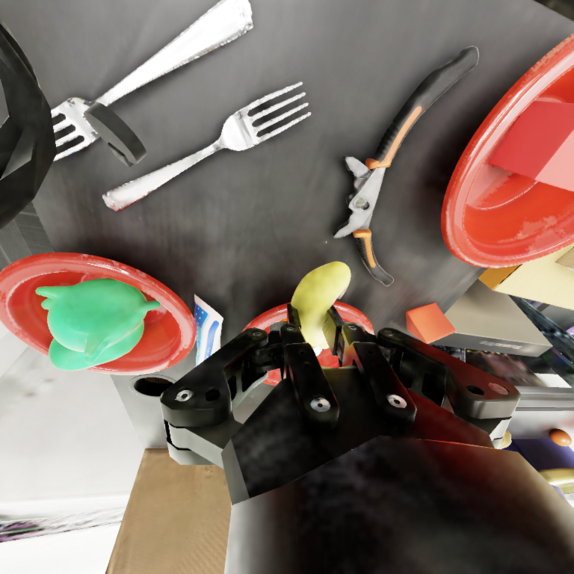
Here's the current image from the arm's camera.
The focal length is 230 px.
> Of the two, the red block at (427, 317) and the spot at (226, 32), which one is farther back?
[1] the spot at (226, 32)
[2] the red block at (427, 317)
[2] the red block at (427, 317)
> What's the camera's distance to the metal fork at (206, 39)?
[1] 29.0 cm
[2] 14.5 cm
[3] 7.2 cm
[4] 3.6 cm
[2] 14.5 cm
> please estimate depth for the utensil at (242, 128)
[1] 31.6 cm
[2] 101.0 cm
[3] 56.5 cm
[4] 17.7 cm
[4] 17.7 cm
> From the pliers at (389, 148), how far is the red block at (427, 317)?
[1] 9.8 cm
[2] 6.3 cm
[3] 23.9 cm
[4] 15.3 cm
[3] 23.9 cm
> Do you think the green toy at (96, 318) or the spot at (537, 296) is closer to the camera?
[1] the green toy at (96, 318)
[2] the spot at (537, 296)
[1] the green toy at (96, 318)
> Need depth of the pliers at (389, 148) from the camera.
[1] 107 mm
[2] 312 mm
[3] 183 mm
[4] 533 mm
[3] 183 mm
